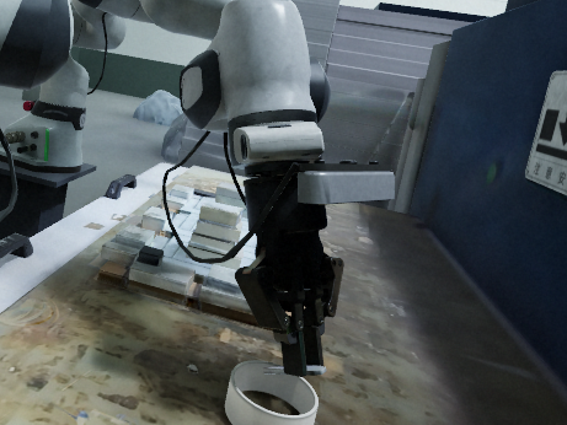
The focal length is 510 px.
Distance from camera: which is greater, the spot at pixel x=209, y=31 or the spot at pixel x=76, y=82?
I think the spot at pixel x=76, y=82.
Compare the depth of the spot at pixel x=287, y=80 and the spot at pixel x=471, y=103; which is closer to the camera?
It looks like the spot at pixel x=287, y=80 is nearer.
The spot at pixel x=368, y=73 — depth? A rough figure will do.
That's 1.95 metres.
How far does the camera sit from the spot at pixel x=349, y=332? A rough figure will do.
It's about 0.76 metres away.
